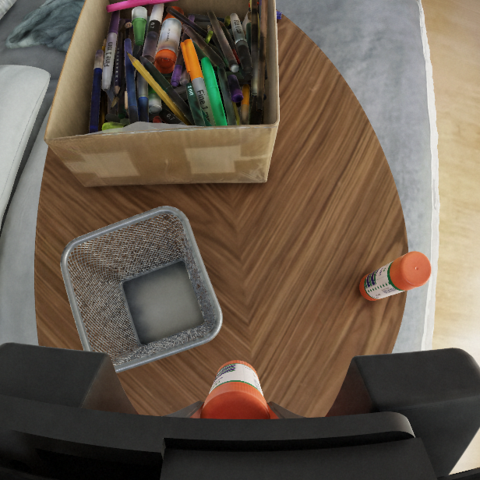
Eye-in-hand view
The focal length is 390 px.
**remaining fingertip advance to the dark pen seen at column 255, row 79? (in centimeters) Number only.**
28

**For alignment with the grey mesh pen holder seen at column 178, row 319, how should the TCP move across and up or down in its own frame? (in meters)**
left by 0.06, then down by 0.09

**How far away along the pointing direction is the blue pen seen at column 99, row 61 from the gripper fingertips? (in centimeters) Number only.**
31

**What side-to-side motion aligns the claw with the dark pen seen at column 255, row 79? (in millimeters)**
right by 18

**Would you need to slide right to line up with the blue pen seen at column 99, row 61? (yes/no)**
No

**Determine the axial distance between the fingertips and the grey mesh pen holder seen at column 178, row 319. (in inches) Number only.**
7

